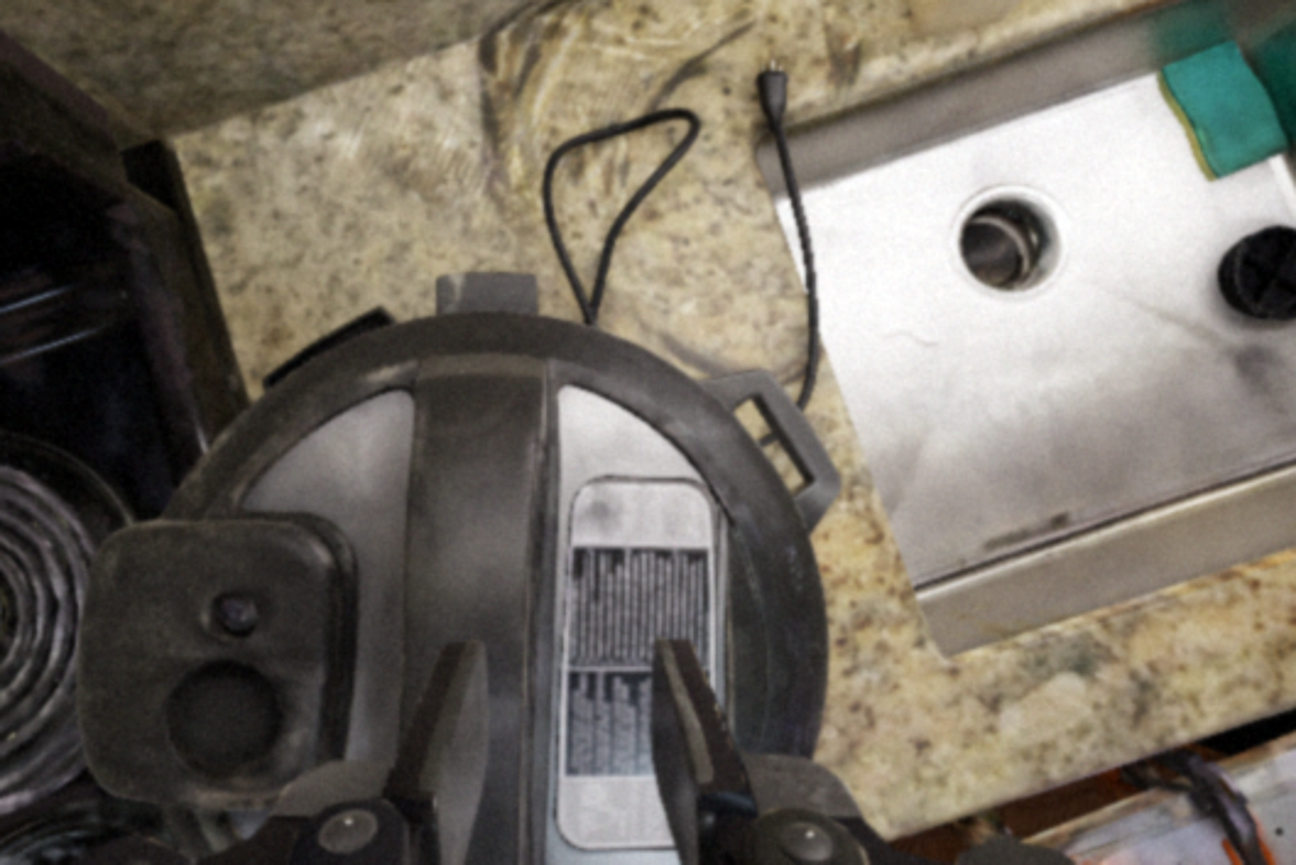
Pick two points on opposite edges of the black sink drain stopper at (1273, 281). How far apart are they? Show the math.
True size ≈ 8.5 cm
Endpoints: (1273, 226), (1273, 320)
Size in the image = 320 - 226 = 94 px
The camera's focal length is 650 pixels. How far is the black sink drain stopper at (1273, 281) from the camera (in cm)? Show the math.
Distance = focal length · true size / size in the image = 650 · 8.5 / 94 = 58.8 cm
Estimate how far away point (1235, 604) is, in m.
0.427
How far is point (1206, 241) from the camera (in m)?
0.600
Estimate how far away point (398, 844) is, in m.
0.065
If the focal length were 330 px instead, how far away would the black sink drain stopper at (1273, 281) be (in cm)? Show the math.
Distance = focal length · true size / size in the image = 330 · 8.5 / 94 = 29.8 cm
